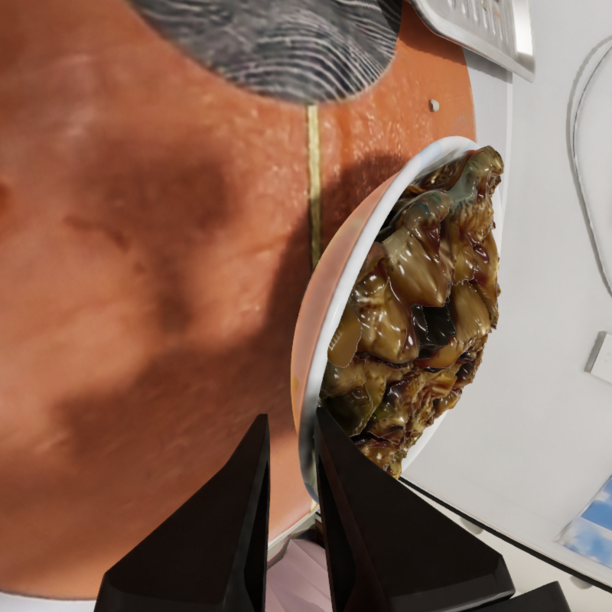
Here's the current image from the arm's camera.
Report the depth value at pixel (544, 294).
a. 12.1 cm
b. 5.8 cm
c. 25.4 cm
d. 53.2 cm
d
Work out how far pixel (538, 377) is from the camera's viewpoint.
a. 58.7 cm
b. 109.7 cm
a
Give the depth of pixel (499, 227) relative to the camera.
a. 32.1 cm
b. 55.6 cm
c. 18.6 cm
c
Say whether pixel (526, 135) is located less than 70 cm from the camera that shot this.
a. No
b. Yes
b
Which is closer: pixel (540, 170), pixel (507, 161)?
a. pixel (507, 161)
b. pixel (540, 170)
a
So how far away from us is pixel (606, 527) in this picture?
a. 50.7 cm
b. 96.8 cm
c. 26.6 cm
a
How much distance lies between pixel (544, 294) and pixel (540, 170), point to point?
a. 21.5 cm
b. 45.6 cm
a
